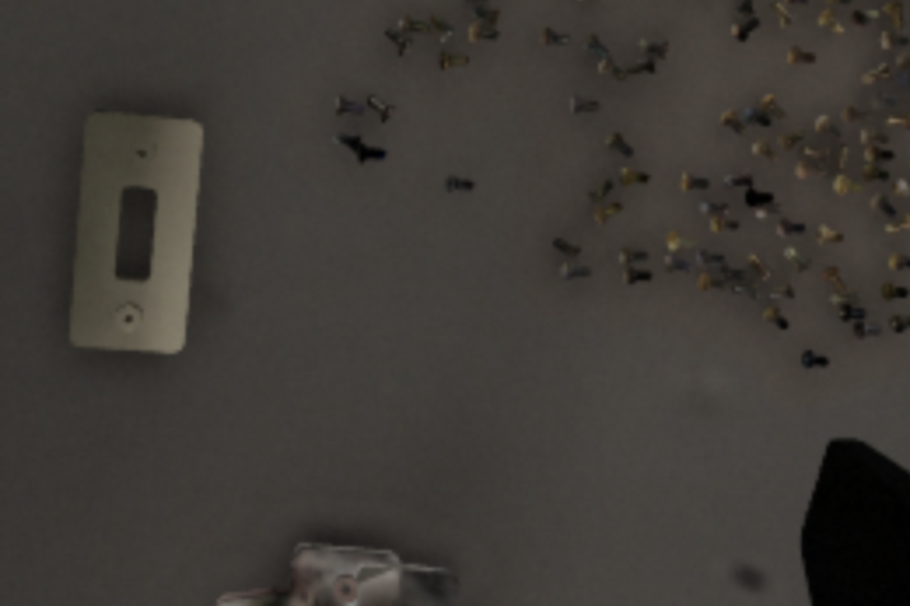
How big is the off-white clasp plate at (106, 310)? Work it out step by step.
True size ~ 4.7 cm
Edge pixels: (127, 350), (145, 116)
Size in pixels = sqrt((145 - 127)**2 + (350 - 116)**2) = 235 px
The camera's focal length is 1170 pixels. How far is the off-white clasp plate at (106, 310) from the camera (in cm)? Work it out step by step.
Distance from the camera = focal length * true size / size in pixels = 1170 * 4.7 / 235 = 23.4 cm
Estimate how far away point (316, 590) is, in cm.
24.2
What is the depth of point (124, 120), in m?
0.23
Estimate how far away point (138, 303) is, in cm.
23.2
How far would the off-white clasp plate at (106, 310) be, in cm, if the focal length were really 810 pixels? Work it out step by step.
Distance from the camera = focal length * true size / size in pixels = 810 * 4.7 / 235 = 16.2 cm
